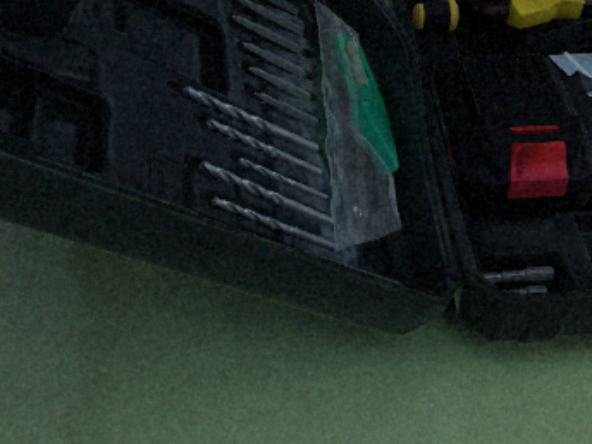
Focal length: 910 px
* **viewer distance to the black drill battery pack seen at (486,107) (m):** 0.49
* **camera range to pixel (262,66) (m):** 0.47
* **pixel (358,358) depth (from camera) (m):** 0.45
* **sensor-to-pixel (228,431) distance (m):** 0.43
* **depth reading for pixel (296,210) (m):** 0.42
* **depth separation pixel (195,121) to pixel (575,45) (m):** 0.17
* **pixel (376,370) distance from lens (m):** 0.45
